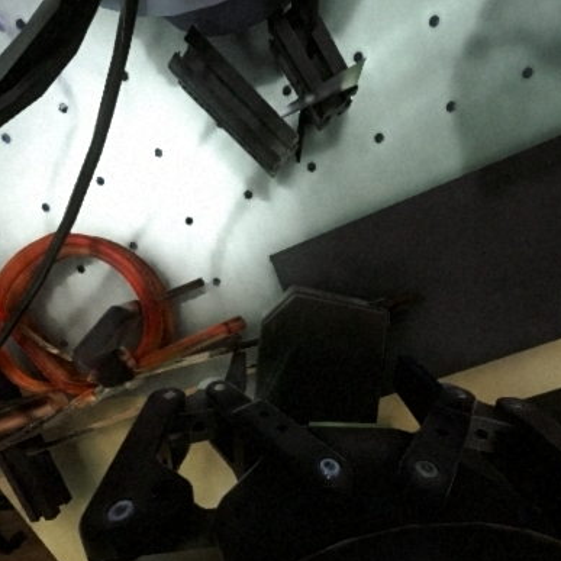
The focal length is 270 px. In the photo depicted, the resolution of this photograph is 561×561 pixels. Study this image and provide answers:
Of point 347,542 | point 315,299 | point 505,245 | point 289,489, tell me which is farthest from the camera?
point 505,245

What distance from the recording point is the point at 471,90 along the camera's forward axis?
0.177m

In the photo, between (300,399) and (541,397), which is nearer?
(300,399)

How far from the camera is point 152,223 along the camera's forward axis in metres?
0.182

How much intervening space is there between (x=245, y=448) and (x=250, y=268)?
11.8cm

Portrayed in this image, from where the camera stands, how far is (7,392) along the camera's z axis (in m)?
0.180

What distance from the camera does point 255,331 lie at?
0.185 m

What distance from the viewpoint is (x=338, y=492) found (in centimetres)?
5.6

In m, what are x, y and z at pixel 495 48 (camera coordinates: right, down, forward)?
(0.111, -0.112, 0.176)

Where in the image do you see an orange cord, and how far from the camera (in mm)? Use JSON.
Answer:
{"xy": [99, 250], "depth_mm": 165}

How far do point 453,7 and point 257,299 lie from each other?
0.180m

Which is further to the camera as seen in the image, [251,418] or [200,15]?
[200,15]

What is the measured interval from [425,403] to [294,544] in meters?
0.094

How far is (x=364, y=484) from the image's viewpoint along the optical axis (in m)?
0.063

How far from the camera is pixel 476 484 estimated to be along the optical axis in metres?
0.065

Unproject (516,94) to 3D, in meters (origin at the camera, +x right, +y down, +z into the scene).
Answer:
(0.127, -0.092, 0.177)

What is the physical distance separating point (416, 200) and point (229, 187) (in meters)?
0.109

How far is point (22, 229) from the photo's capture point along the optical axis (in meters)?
0.183
